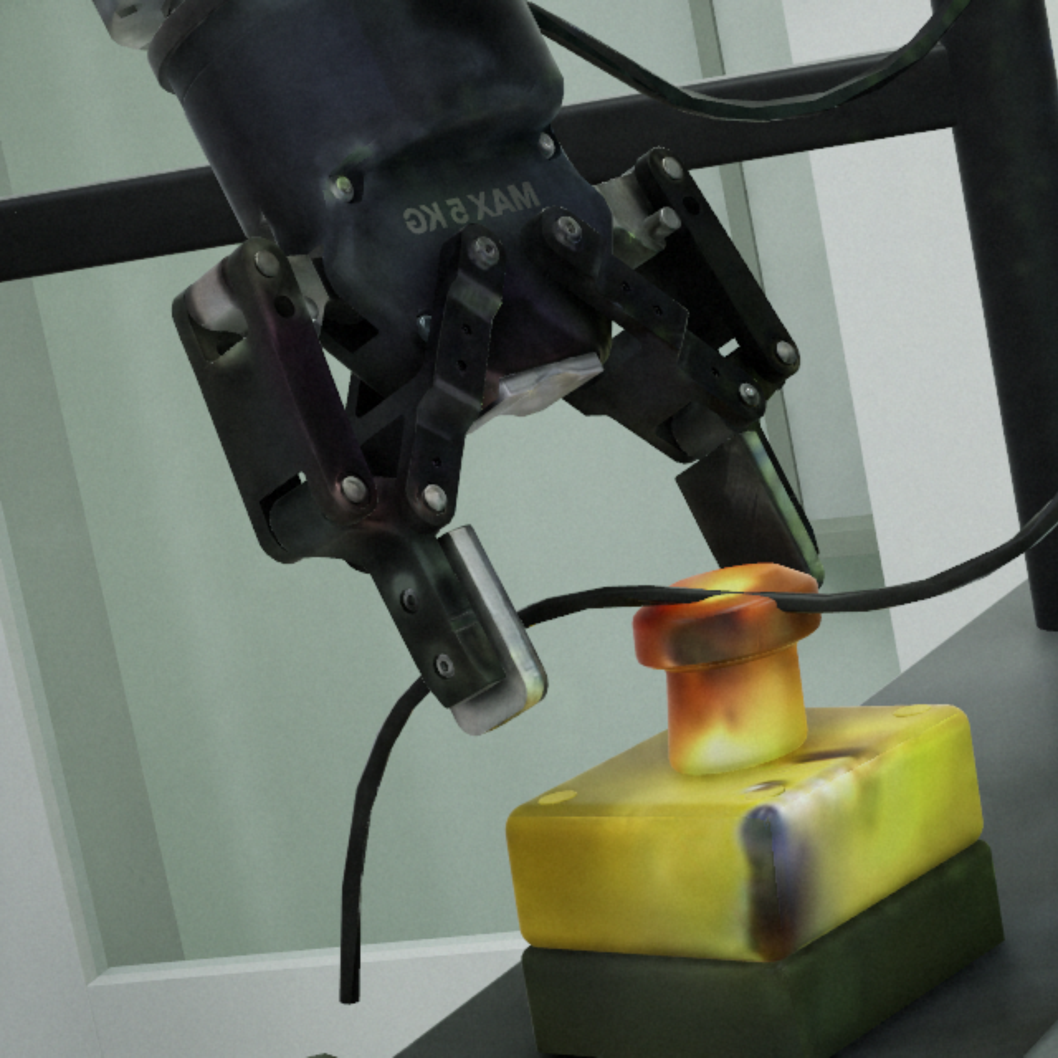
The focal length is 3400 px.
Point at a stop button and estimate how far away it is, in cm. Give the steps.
Position in the image: (642, 911)
Endpoints: (509, 858), (980, 800)
Apparent span = √((980 − 509)² + (858 − 800)²) = 475 px
Physical span ≈ 9.9 cm
Distance = focal length × physical span ÷ apparent span = 3400 × 9.9 ÷ 475 = 70.9 cm
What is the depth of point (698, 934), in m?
0.672
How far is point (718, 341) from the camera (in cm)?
76.2
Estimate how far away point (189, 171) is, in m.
0.992
